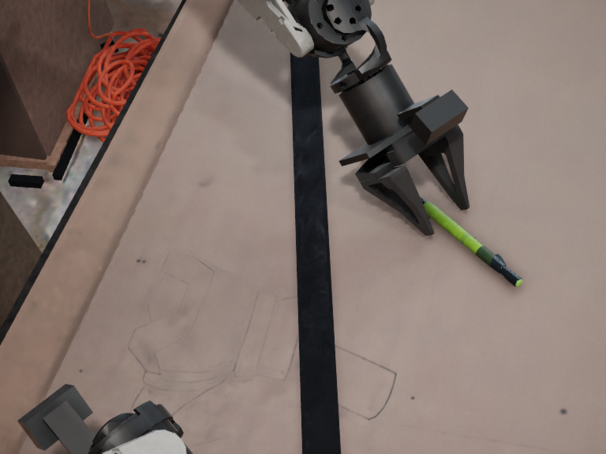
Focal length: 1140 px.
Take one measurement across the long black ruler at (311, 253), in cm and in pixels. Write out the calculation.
True size ≈ 3.2 cm
Edges: (295, 254), (329, 252)
Size in pixels = √((329 − 295)² + (254 − 252)²) = 34 px
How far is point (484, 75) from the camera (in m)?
1.23
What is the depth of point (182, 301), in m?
1.06
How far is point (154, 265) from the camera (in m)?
1.09
